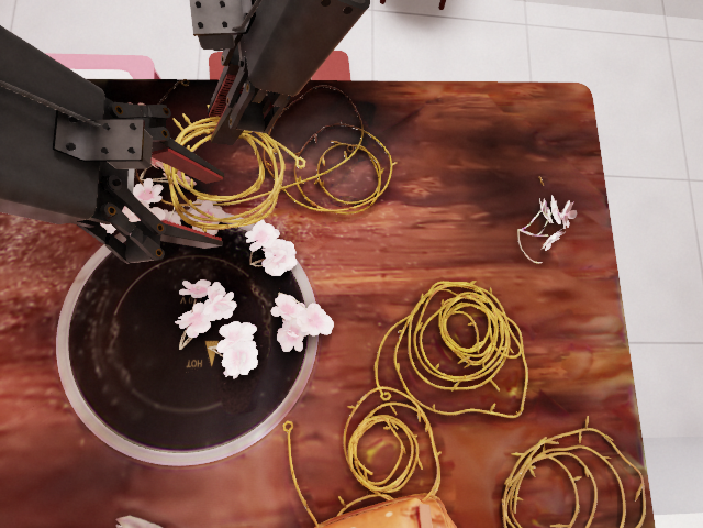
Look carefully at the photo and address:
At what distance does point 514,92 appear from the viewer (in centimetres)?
60.8

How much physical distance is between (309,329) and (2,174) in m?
0.335

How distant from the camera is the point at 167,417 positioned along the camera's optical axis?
477mm

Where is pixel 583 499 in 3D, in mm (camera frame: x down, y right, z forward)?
(307, 303, 516)

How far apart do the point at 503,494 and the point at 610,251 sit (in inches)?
14.60

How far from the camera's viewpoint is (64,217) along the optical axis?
0.809 ft

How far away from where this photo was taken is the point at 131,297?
49.6 centimetres

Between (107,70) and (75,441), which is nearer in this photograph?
(75,441)

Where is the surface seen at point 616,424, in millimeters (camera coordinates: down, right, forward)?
(217, 360, 538)

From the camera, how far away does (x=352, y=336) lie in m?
0.519

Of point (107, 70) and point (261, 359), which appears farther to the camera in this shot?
point (107, 70)

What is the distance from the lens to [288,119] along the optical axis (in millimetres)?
560

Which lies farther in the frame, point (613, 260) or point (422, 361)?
point (613, 260)

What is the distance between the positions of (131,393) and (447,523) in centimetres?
39.8

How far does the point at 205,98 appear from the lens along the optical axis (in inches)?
21.73

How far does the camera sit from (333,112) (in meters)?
0.570

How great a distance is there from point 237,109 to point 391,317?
1.055ft
